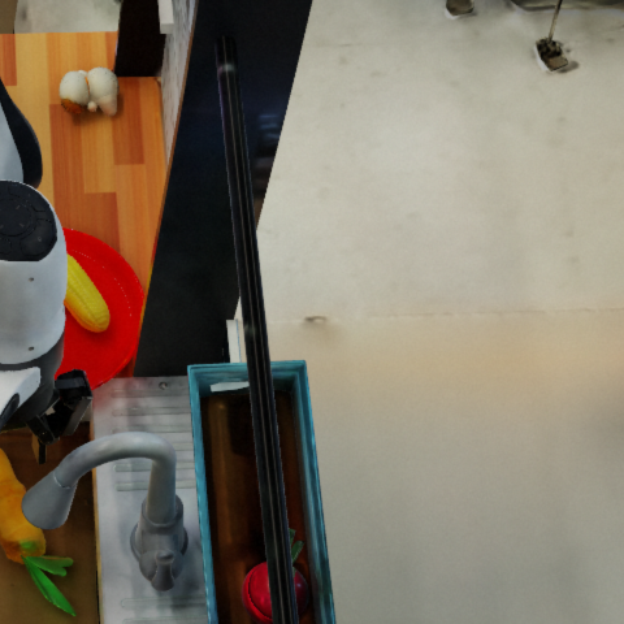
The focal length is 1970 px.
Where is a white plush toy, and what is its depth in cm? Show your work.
Location: (100, 89)
Edge pixels: (58, 90), (119, 92)
Apparent size = √((119 − 58)² + (92 − 90)²) = 61 px
Actual size ≈ 6.0 cm
Distance from the camera = focal length × actual size / apparent size = 1970 × 6.0 / 61 = 193.8 cm
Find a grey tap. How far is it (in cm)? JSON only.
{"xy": [39, 510], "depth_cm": 154.9}
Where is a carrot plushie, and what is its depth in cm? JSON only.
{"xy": [26, 544], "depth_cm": 175.6}
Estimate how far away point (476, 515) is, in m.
2.37
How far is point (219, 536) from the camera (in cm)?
156.0
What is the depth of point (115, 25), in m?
2.72
